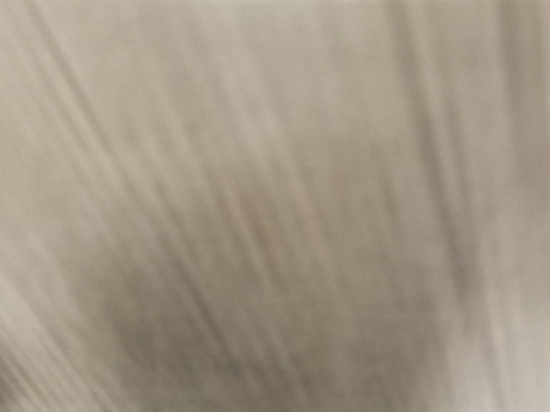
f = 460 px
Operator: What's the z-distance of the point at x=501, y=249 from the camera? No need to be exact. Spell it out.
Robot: Eleven centimetres.
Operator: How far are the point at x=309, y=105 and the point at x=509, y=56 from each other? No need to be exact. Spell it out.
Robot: Four centimetres.
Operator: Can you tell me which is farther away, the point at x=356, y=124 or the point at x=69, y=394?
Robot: The point at x=69, y=394.
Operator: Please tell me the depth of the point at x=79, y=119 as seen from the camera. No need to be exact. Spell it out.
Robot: Ten centimetres.
